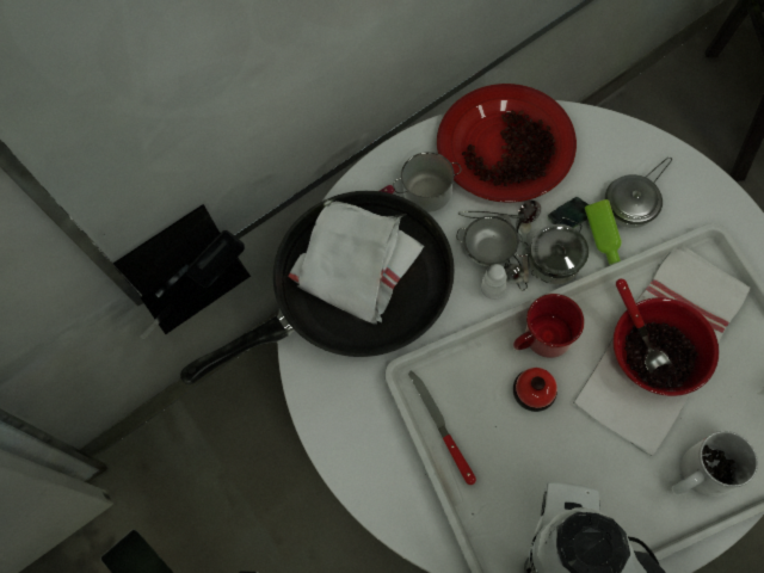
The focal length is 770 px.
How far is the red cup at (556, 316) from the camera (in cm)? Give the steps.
Actual size ≈ 11.2 cm
Edges: (539, 355), (566, 296)
Size in the image = √((566 - 539)² + (355 - 296)²) = 65 px
Depth = focal length × actual size / size in the image = 770 × 11.2 / 65 = 132.7 cm
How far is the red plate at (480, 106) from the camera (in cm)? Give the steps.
Actual size ≈ 25.9 cm
Edges: (436, 143), (576, 143)
Size in the image = 576 - 436 = 140 px
Depth = focal length × actual size / size in the image = 770 × 25.9 / 140 = 142.4 cm
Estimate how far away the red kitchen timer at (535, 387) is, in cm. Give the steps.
Actual size ≈ 7.2 cm
Edges: (535, 367), (535, 411)
Size in the image = 411 - 367 = 44 px
Depth = focal length × actual size / size in the image = 770 × 7.2 / 44 = 126.0 cm
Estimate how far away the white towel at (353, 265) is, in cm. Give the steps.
Actual size ≈ 17.8 cm
Edges: (333, 305), (379, 215)
Size in the image = √((379 - 333)² + (305 - 215)²) = 101 px
Depth = focal length × actual size / size in the image = 770 × 17.8 / 101 = 135.7 cm
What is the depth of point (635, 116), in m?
2.328
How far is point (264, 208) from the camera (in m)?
1.607
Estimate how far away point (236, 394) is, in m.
2.069
